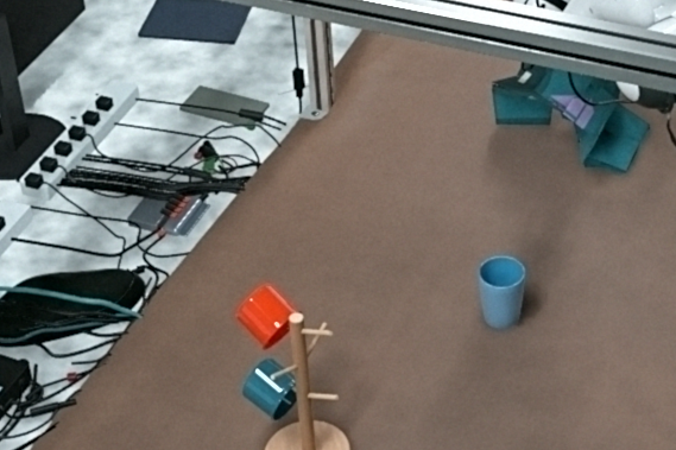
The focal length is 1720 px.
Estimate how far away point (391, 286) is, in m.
3.012
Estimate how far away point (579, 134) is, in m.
3.340
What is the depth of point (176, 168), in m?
3.248
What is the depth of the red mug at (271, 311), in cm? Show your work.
Actual size ≈ 7.0 cm
Endpoints: (250, 332), (285, 298)
Size in the image = √((285 - 250)² + (332 - 298)²) = 49 px
Depth = focal length × actual size / size in the image = 1720 × 7.0 / 49 = 245.7 cm
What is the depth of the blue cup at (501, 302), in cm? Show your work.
Actual size ≈ 12.3 cm
Endpoints: (501, 256), (501, 328)
Size in the image = 328 - 256 = 72 px
Depth = focal length × actual size / size in the image = 1720 × 12.3 / 72 = 293.8 cm
